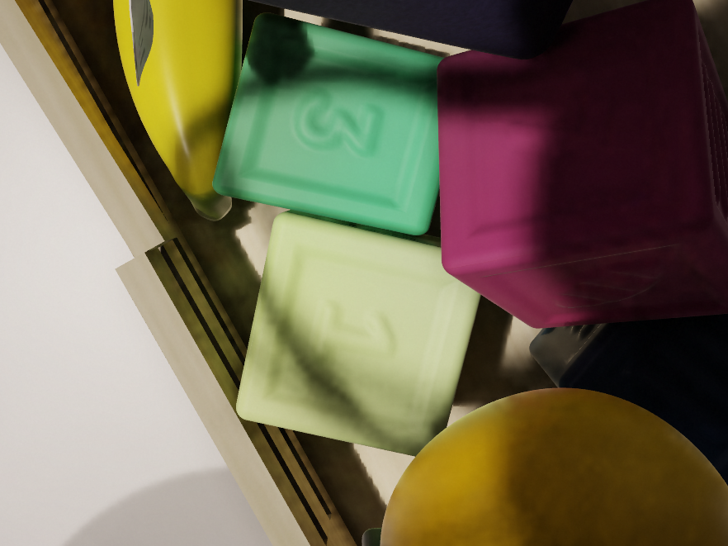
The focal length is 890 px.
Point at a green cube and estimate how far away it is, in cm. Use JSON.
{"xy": [344, 154], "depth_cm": 21.6}
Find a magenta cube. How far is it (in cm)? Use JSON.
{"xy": [582, 197], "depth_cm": 17.5}
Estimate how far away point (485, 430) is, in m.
0.141
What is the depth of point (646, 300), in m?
0.199
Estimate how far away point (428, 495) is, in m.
0.139
